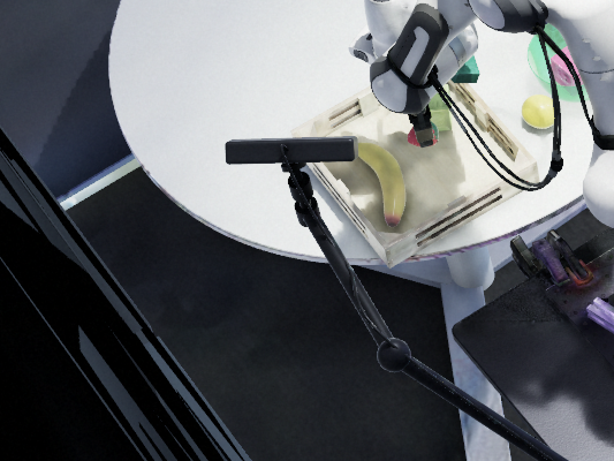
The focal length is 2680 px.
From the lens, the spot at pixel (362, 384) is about 4.97 m away.
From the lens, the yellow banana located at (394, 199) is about 4.22 m away.
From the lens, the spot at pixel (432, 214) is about 4.23 m away.
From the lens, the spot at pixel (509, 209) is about 4.22 m away.
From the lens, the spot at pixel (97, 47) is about 5.12 m away.
